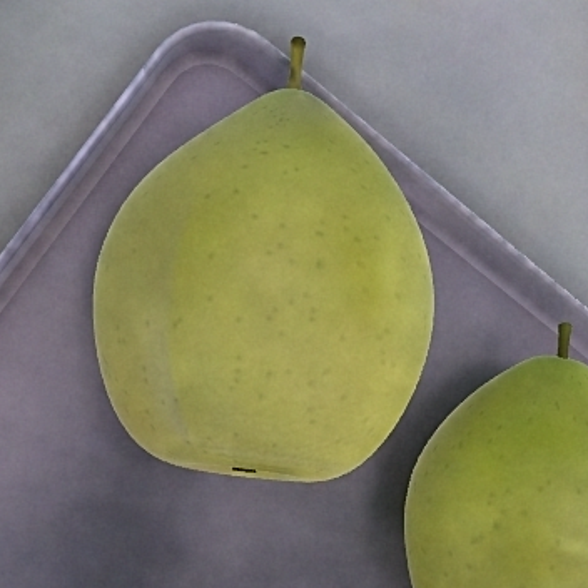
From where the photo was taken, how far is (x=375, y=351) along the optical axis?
0.528ft

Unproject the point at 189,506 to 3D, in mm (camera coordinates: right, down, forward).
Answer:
(-28, 57, 227)

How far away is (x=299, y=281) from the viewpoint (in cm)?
15.3

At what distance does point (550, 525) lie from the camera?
0.599ft

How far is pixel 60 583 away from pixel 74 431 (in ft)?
0.127

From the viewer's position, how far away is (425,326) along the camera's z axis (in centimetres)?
17.5

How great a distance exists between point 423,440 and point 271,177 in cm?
11.8

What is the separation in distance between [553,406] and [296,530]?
0.084 m

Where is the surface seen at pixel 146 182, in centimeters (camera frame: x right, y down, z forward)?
(-3.0, -2.3, 17.4)

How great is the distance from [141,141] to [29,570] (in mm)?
112

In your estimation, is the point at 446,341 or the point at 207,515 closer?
the point at 207,515

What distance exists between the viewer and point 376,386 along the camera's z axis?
0.537 feet

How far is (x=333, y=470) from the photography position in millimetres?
173

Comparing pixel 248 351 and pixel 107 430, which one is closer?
pixel 248 351

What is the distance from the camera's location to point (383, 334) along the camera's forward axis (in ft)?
0.531

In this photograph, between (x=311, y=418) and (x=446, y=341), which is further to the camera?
(x=446, y=341)

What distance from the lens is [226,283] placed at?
15.2cm
